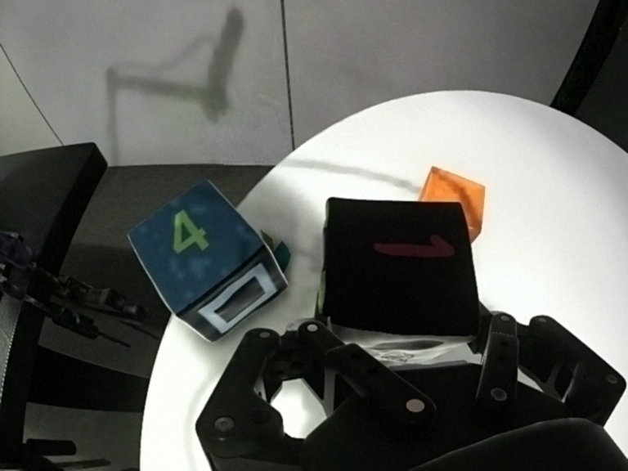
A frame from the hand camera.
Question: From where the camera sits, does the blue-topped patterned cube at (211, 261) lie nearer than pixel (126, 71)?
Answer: yes

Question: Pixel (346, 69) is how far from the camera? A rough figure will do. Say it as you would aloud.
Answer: eighty-seven centimetres

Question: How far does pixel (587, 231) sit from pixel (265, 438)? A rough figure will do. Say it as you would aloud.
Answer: forty-two centimetres

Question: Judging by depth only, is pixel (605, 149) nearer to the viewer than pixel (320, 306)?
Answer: no

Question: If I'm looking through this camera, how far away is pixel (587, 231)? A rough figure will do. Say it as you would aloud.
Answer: twenty-eight centimetres

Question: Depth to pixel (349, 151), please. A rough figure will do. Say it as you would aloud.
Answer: thirty-four centimetres

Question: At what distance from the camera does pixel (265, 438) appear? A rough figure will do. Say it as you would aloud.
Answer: seven centimetres

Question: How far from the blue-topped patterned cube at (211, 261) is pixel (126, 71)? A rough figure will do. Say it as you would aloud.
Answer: one hundred ten centimetres

